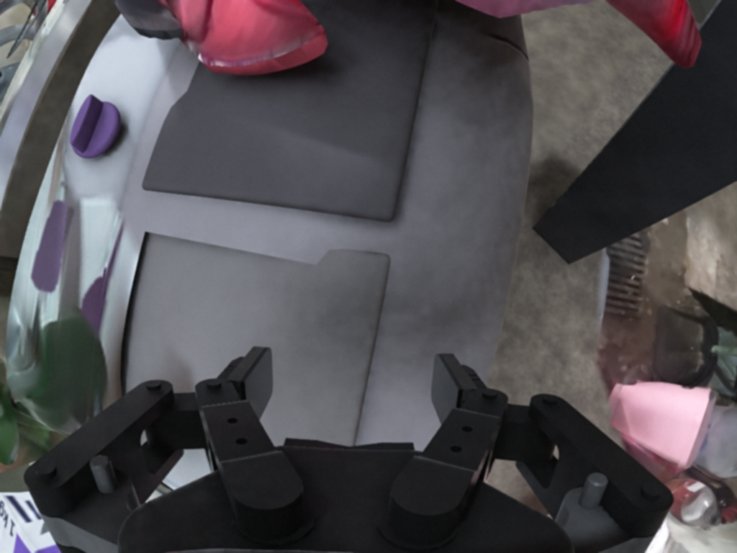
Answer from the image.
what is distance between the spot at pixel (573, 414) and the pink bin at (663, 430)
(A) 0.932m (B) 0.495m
(A)
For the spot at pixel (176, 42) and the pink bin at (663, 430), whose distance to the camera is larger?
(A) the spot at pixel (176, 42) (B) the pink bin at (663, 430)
(B)
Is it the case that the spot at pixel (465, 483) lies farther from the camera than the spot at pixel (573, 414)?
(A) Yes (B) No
(B)
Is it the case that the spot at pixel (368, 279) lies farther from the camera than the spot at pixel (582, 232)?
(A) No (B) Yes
(A)
